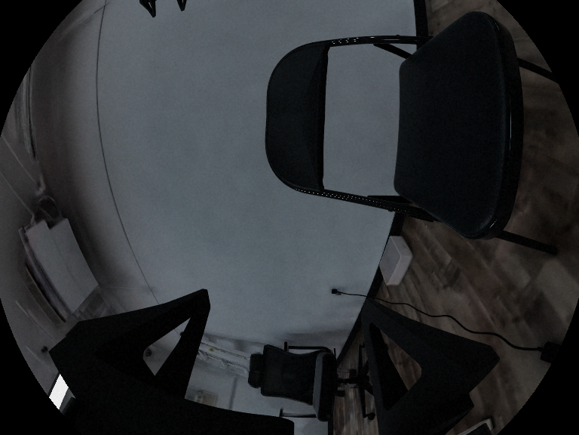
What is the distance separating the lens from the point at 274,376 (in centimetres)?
145.8

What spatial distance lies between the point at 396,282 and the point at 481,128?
115.0 cm

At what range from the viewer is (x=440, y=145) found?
0.984 ft

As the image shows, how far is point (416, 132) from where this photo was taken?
0.389 metres

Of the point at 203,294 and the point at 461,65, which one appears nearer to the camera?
the point at 203,294

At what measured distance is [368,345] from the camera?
0.090 m

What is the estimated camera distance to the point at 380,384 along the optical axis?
2.68 inches

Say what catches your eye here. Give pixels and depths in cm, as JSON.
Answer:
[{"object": "black power cord", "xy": [492, 333], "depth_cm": 34.3}, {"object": "black office chair", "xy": [276, 380], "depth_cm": 143.1}, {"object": "white box", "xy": [396, 265], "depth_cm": 105.6}]

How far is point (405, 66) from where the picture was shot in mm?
385

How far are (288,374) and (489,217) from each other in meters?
1.861

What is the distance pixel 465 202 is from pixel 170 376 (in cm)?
38.7

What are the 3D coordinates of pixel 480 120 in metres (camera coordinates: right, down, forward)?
(0.277, -0.140, 0.184)

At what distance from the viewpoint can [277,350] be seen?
1.602 metres

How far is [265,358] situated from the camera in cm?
159.4

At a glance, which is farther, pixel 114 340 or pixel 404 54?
pixel 404 54

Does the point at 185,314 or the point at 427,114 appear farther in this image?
the point at 427,114

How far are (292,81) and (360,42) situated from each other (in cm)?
22.4

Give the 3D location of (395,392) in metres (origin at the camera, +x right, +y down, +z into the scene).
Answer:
(0.050, 0.082, 0.063)
